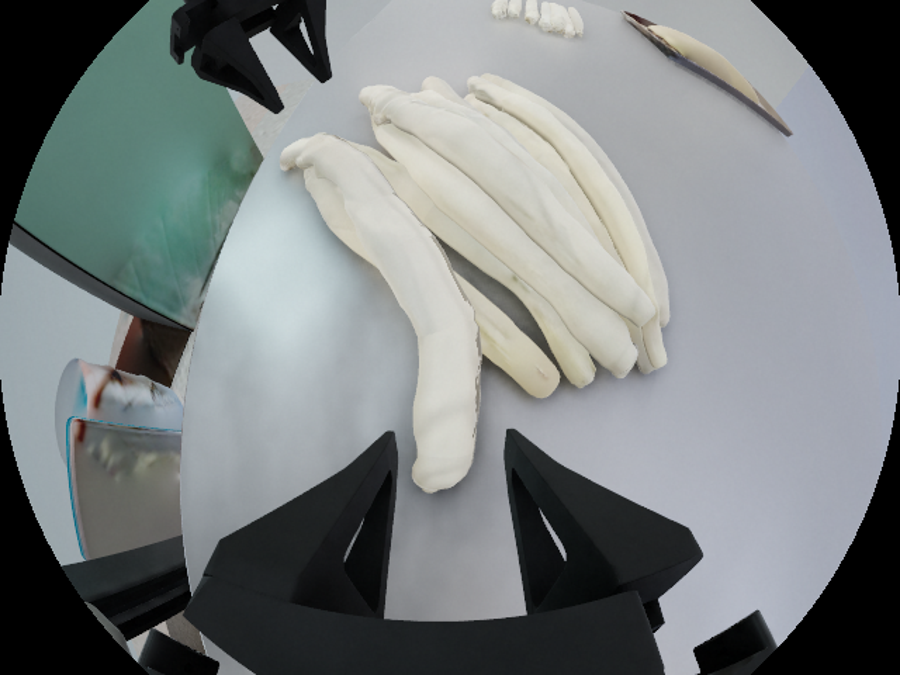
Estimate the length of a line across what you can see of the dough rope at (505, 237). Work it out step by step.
True span: about 2.5 cm
Endpoints: (490, 254), (517, 226)
Span in the image = sqrt((517 - 490)^2 + (254 - 226)^2) = 39 px
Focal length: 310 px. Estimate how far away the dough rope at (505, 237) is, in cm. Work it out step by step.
Depth = focal length * true span / span in the image = 310 * 2.5 / 39 = 19.9 cm
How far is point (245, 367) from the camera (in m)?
0.20
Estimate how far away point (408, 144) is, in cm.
22.3
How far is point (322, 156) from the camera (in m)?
0.20
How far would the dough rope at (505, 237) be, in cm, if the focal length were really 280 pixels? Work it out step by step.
Depth = focal length * true span / span in the image = 280 * 2.5 / 39 = 17.9 cm
